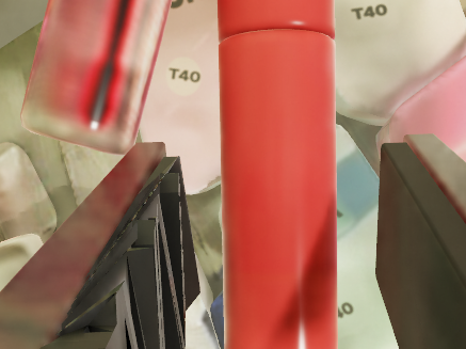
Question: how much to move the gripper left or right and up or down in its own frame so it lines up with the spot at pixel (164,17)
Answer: Left: 0.018 m and up: 0.023 m

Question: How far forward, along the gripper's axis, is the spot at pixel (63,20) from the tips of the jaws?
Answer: 0.011 m

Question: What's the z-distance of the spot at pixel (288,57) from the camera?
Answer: 0.085 m

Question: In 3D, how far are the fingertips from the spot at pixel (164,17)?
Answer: 0.035 m

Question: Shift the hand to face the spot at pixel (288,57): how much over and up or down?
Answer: Right: 0.000 m and up: 0.019 m

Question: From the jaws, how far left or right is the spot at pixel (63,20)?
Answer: Left: 0.030 m

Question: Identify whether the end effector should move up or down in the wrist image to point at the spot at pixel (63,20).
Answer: Up

